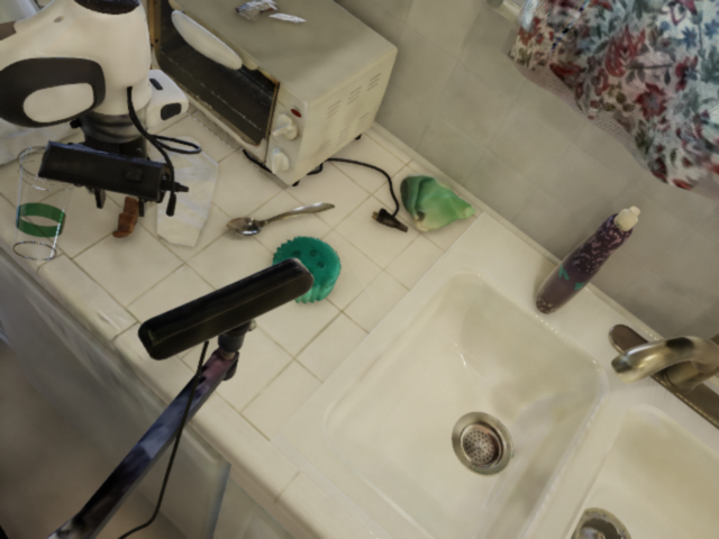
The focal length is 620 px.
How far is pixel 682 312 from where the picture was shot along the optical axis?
1.018 metres

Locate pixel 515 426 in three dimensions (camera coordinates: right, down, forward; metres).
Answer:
(0.284, 0.286, 1.139)

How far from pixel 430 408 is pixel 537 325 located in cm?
24.0

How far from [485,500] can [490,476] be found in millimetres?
52

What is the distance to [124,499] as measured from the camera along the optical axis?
0.584 m

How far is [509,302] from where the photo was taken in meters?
1.060

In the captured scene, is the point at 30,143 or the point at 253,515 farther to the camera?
the point at 253,515

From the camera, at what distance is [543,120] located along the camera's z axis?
3.177 feet

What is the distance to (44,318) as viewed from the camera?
101.5 centimetres

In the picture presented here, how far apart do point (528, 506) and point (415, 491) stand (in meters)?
0.187

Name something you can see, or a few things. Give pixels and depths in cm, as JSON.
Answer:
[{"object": "dish soap", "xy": [564, 280], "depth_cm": 97.0}, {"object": "crumpled packet", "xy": [249, 10], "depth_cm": 96.3}, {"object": "green cloth", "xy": [442, 208], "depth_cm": 109.6}]

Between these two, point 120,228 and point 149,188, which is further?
point 120,228

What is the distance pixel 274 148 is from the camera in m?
1.002

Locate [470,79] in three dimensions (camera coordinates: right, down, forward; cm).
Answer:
(17.9, -30.7, 100.6)

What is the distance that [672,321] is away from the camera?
1041 mm

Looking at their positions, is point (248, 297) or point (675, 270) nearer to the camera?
point (248, 297)

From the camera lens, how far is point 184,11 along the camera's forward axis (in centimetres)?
95.1

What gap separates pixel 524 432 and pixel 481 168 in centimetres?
48.2
